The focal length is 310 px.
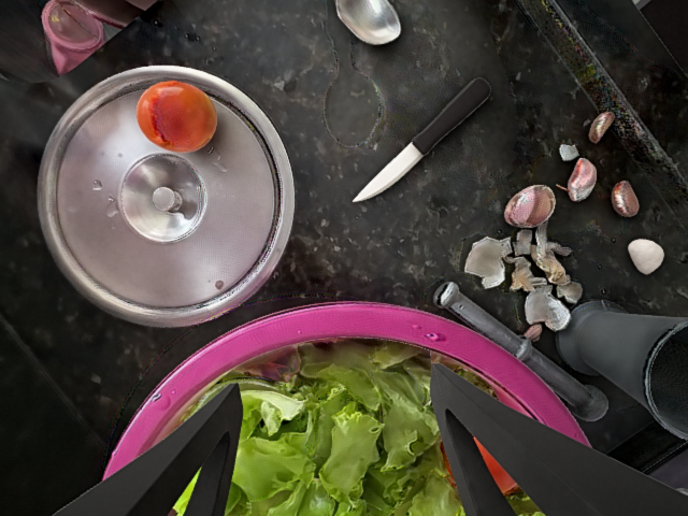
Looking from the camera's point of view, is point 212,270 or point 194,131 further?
point 212,270

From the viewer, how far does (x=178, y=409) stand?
0.587 ft

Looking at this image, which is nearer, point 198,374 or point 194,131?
point 198,374

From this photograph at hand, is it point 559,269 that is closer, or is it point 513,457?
point 513,457

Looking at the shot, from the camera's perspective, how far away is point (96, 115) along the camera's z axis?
10.28 inches

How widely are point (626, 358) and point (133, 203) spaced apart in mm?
390

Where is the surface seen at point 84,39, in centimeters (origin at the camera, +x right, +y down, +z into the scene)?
(-27.5, -23.2, 32.5)

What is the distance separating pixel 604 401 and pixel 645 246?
0.127 m

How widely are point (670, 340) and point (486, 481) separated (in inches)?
9.39

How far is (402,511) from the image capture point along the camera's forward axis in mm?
207

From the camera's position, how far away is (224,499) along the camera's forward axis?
0.090 m

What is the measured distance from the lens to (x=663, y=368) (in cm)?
22.4

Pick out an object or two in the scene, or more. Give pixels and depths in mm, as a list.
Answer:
- grey pestle (581, 398): 241 mm
- orange red tomato (184, 125): 215 mm
- small knife (375, 187): 254 mm
- round steel pot lid (161, 235): 271 mm
- large pink basin (516, 389): 173 mm
- curled garlic skin (553, 313): 254 mm

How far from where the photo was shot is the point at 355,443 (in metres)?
0.187

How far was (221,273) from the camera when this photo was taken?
0.263 metres

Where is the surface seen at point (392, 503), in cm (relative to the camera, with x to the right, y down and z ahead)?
(3.3, 16.5, 20.6)

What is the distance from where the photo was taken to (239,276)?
26.5 cm

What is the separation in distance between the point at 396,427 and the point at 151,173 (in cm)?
28.5
